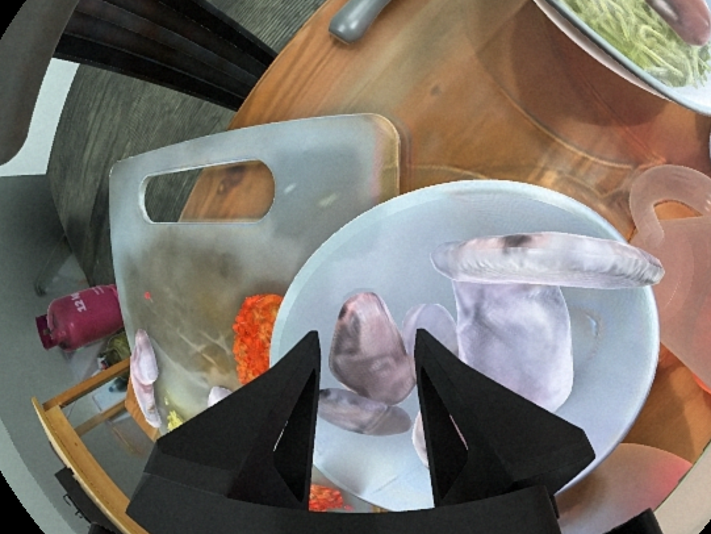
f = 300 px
1. How far into the scene is the large pink gas bottle seen at 79,318, counting from the camera?
108.3 centimeters
2. Which lies at a shorter distance from the camera: the spot at pixel 301,364 or the spot at pixel 371,478?
the spot at pixel 301,364
3. Tell me by how much the spot at pixel 120,230 is farther from the camera than the spot at pixel 276,325.
9.3 centimeters
4. Which sits further from the lens, the spot at pixel 293,425 or the spot at pixel 155,262?
the spot at pixel 155,262
5. What depth does the camera see the spot at pixel 346,405 at?
12.3 centimeters
